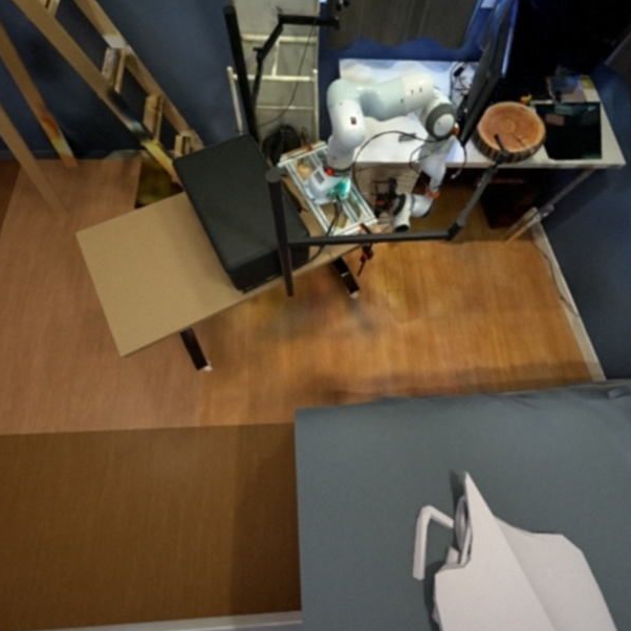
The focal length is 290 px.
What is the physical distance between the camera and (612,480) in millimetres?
1063

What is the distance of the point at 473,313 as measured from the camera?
2074 mm

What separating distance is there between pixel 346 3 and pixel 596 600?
2289 mm

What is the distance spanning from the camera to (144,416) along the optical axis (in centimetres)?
182.2

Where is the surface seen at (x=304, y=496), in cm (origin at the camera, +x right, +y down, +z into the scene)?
(-3.8, 63.9, 103.3)

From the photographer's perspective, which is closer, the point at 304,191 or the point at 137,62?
the point at 304,191

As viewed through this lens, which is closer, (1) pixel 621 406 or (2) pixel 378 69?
(1) pixel 621 406

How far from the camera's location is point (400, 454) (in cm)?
108.6

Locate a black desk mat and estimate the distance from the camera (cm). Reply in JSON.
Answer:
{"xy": [573, 145], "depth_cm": 159.3}

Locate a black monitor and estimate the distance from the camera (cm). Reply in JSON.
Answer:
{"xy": [497, 60], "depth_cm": 120.4}

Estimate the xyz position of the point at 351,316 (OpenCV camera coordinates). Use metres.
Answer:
(0.254, 0.005, 2.045)

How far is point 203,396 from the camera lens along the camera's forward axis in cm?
186.4

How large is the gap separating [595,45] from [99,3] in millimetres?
2590

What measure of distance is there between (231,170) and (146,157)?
169.9cm

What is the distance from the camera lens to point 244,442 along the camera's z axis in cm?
179.2

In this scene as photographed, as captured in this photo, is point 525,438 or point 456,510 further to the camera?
point 525,438

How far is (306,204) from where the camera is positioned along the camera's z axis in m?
1.371

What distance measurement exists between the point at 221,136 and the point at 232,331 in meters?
1.466

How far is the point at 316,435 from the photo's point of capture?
1104 millimetres
